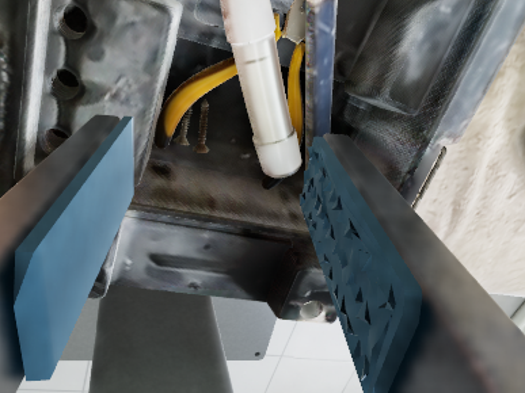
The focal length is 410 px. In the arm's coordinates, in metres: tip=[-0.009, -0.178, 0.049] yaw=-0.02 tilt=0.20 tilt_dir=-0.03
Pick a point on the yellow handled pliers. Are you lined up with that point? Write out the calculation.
Yellow handled pliers: at (171, 115)
Going straight down, the gripper lands at: (176, 69)
Error right in the image ≈ -0.003 m
Error up in the image ≈ -0.020 m
Image right, in the arm's axes = (cos(yaw), sin(yaw)) = (cos(-0.02), sin(-0.02)) = (1.000, -0.020)
Image up, in the arm's axes = (-sin(yaw), cos(yaw)) = (0.020, 1.000)
Move = error right · image right + error up · image up = -0.003 · (1.000, -0.020) + (-0.020) · (0.020, 1.000) = (-0.003, -0.020) m
Target = tip + move = (-0.009, -0.178) + (-0.003, -0.020) = (-0.012, -0.198) m
Length of the move = √((-0.003)² + (-0.020)²) = 0.02022 m
Lined up (within 0.02 m)? 0.02022 ≥ 0.02, so no
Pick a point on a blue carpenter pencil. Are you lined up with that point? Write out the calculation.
Blue carpenter pencil: at (318, 100)
Going straight down, the gripper lands at: (176, 69)
Error right in the image ≈ 0.066 m
Error up in the image ≈ -0.008 m
Image right, in the arm's axes = (cos(yaw), sin(yaw)) = (cos(-0.02), sin(-0.02)) = (1.000, -0.020)
Image up, in the arm's axes = (-sin(yaw), cos(yaw)) = (0.020, 1.000)
Move = error right · image right + error up · image up = 0.066 · (1.000, -0.020) + (-0.008) · (0.020, 1.000) = (0.066, -0.009) m
Target = tip + move = (-0.009, -0.178) + (0.066, -0.009) = (0.057, -0.187) m
Length of the move = √(0.066² + (-0.009)²) = 0.067 m
Lined up (within 0.02 m)? 0.067 ≥ 0.02, so no
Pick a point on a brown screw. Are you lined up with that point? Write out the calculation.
Brown screw: at (205, 149)
Going straight down, the gripper lands at: (176, 69)
Error right in the image ≈ 0.017 m
Error up in the image ≈ -0.040 m
Image right, in the arm's axes = (cos(yaw), sin(yaw)) = (cos(-0.02), sin(-0.02)) = (1.000, -0.020)
Image up, in the arm's axes = (-sin(yaw), cos(yaw)) = (0.020, 1.000)
Move = error right · image right + error up · image up = 0.017 · (1.000, -0.020) + (-0.040) · (0.020, 1.000) = (0.016, -0.040) m
Target = tip + move = (-0.009, -0.178) + (0.016, -0.040) = (0.007, -0.218) m
Length of the move = √(0.016² + (-0.040)²) = 0.043 m
Lined up (within 0.02 m)? 0.043 ≥ 0.02, so no
